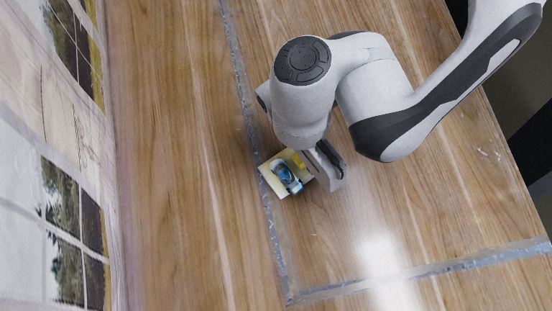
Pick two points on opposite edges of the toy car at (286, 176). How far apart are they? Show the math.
Real size ≈ 7.7 cm
Edge pixels: (273, 159), (299, 192)
Size in the image = √((299 - 273)² + (192 - 159)²) = 42 px
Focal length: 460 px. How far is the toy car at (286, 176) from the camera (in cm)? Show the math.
Distance = focal length · real size / size in the image = 460 · 7.7 / 42 = 84.3 cm
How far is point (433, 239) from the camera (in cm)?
81.3
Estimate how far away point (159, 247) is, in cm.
82.3
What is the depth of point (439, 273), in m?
0.79
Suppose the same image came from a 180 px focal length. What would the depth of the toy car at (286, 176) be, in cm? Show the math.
Distance = focal length · real size / size in the image = 180 · 7.7 / 42 = 33.0 cm
